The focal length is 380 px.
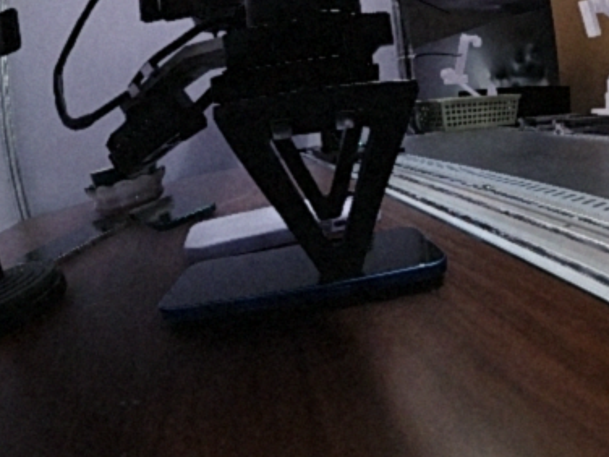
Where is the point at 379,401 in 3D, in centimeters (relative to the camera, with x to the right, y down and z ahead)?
(2.2, 5.4, 10.8)

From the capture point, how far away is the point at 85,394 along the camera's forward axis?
0.427 feet

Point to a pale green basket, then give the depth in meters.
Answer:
(421, 117), 0.983 meters

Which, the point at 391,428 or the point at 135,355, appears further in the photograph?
the point at 135,355

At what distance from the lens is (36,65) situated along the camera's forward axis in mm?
717

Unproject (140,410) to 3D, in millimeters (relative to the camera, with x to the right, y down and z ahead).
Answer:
(-63, 65, 119)

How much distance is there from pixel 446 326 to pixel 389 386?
0.040m

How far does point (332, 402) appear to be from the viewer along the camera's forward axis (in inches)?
4.40

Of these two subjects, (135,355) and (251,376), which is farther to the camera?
(135,355)

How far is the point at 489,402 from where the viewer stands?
94 mm

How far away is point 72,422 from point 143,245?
23.1 cm

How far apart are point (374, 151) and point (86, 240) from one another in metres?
0.346

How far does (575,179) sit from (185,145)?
0.785 metres

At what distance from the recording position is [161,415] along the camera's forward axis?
11.6 centimetres

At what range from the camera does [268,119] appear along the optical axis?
115mm

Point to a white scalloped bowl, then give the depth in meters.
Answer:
[141,183], 0.522 meters

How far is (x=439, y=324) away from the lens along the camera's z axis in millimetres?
140

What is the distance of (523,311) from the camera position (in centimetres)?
13.2

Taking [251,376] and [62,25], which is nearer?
[251,376]
